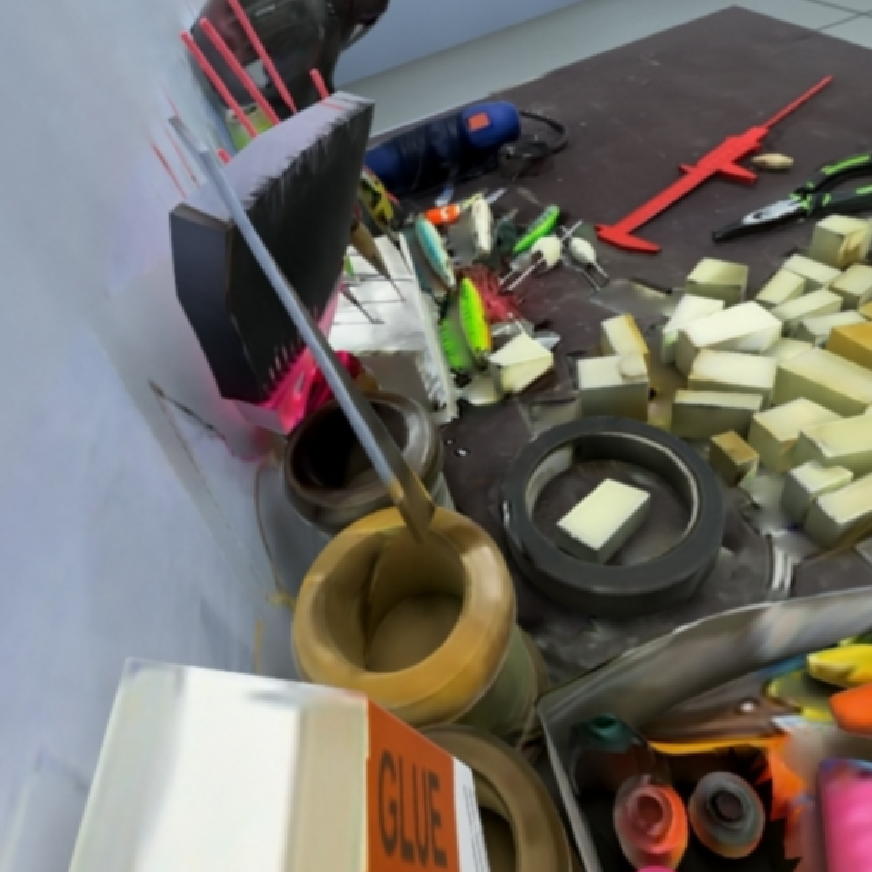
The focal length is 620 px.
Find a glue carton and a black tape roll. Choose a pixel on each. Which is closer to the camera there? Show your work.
Glue carton: pixel (277, 808), depth ≈ 10.0 cm
Black tape roll: pixel (633, 594), depth ≈ 28.0 cm
Comparison: 10.0 < 28.0
Closer to the camera: glue carton
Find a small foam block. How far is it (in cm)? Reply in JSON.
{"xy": [863, 505], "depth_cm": 28.1}
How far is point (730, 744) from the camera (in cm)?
22.6
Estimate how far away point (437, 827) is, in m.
0.133
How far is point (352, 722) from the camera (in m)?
0.114
